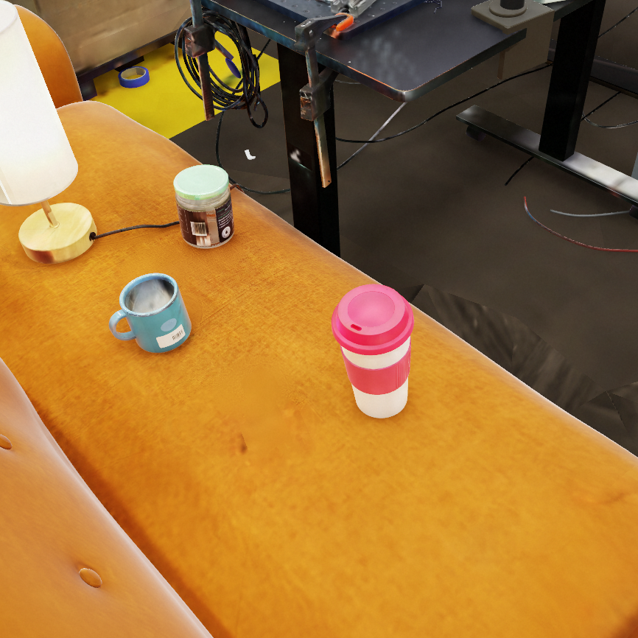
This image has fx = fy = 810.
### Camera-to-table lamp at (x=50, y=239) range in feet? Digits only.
4.3

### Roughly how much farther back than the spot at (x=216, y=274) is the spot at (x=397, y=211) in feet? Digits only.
2.6

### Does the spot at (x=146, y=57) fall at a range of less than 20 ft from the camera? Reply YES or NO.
YES

